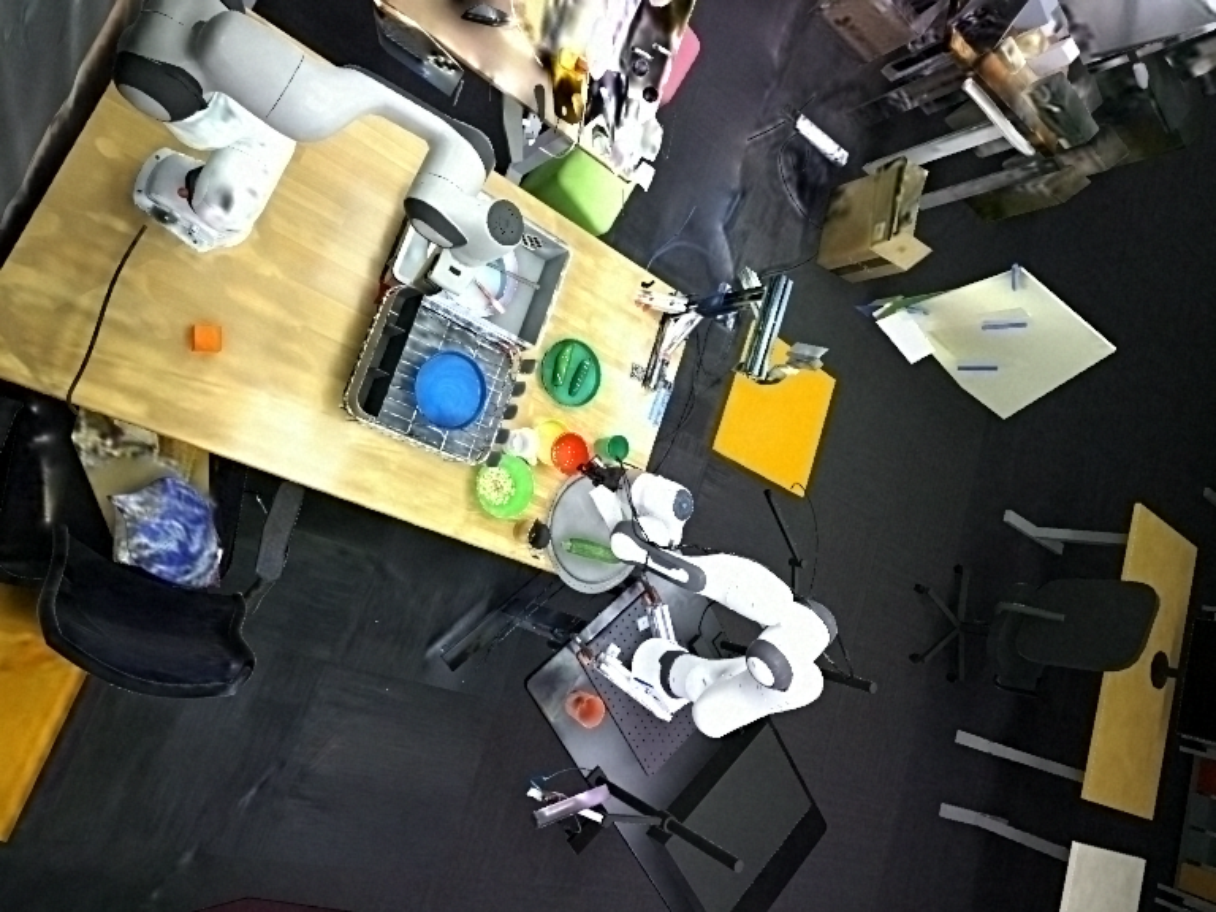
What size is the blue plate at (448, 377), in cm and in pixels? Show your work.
Real span ≈ 18.5 cm
Edges: (422, 362), (478, 417)
Span in the image = sqrt((478 - 422)^2 + (417 - 362)^2) = 78 px
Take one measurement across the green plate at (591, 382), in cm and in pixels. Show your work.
Real span ≈ 18.5 cm
Edges: (570, 338), (570, 406)
Span in the image = 406 - 338 = 68 px
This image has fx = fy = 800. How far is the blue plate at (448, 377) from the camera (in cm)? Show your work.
Depth = focal length * real span / span in the image = 800 * 18.5 / 78 = 189.7 cm
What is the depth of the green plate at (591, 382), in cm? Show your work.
Depth = focal length * real span / span in the image = 800 * 18.5 / 68 = 217.6 cm
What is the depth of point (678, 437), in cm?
335.2
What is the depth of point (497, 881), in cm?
289.5
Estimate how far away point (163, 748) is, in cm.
230.3
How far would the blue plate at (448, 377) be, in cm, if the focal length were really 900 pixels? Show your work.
Depth = focal length * real span / span in the image = 900 * 18.5 / 78 = 213.5 cm
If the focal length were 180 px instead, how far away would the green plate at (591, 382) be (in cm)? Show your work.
Depth = focal length * real span / span in the image = 180 * 18.5 / 68 = 49.0 cm
